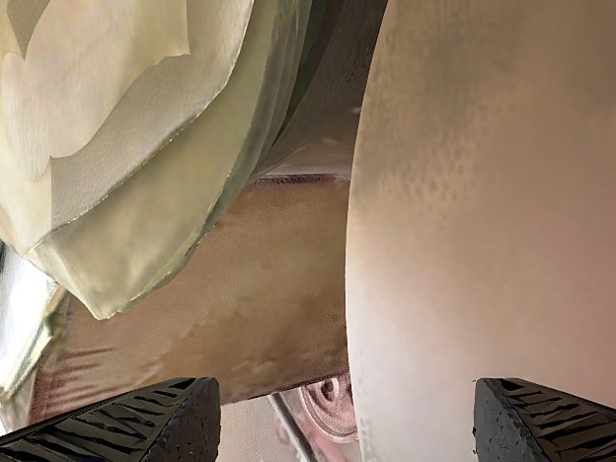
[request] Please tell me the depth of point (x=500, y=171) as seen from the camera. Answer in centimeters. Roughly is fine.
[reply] 17
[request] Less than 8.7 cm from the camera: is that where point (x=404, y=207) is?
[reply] No.
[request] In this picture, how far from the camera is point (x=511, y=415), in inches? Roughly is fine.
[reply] 3
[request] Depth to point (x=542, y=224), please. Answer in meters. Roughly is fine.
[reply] 0.17
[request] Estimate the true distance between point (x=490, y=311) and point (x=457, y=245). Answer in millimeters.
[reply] 19
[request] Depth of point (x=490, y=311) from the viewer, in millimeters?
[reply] 181
